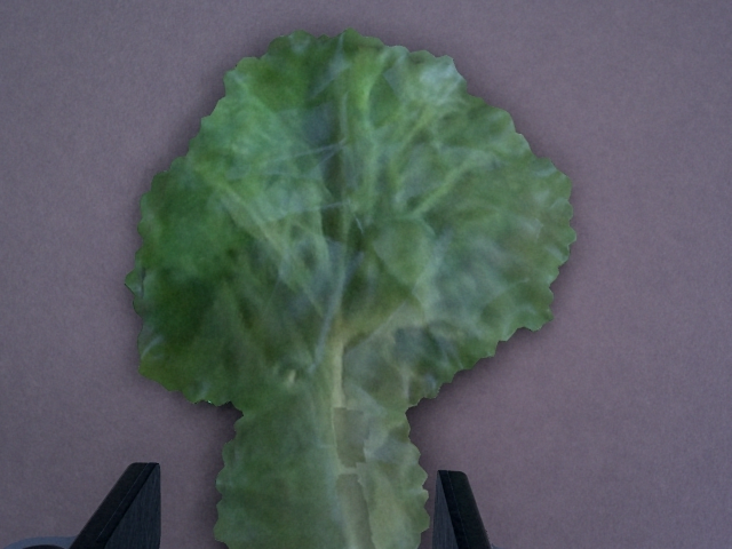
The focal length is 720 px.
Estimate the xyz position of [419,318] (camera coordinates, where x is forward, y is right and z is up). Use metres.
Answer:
(0.200, 0.015, -0.012)

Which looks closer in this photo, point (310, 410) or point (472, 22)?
point (310, 410)

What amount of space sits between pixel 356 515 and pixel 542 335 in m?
0.075

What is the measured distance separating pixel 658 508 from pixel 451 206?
0.348ft

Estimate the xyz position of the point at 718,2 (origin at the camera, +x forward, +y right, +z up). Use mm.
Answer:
(222, 109, 84)

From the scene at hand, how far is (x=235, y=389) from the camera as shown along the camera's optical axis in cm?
20.1

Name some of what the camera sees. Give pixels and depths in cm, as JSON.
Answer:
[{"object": "green lettuce leaf", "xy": [319, 203], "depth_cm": 19.5}]

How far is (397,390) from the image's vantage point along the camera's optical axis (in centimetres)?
19.9

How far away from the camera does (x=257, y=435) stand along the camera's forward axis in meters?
0.196

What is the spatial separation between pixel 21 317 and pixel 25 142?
51mm

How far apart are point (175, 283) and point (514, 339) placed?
0.323 feet

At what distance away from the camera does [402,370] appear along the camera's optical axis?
0.654ft

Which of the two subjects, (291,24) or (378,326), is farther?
(291,24)

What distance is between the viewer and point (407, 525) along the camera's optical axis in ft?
0.623

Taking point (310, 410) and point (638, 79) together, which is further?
point (638, 79)

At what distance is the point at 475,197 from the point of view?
20.4 centimetres

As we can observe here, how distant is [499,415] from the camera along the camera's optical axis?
0.209 meters

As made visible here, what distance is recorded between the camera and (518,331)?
8.33 inches
